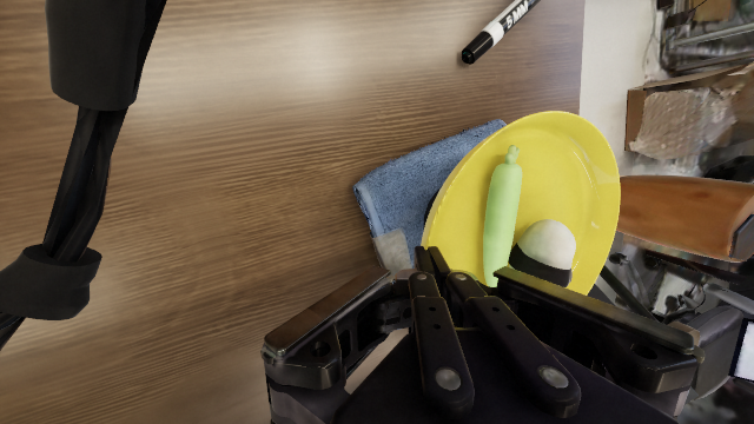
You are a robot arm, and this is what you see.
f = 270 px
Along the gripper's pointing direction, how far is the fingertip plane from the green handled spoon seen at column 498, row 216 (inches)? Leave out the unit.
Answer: 0.6
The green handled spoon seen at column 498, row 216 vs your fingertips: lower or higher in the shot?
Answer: higher
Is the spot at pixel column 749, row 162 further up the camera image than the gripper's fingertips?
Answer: yes
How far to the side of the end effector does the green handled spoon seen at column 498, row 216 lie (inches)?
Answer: 1.9 right
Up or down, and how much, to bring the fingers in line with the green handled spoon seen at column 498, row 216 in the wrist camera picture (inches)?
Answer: 1.0 up
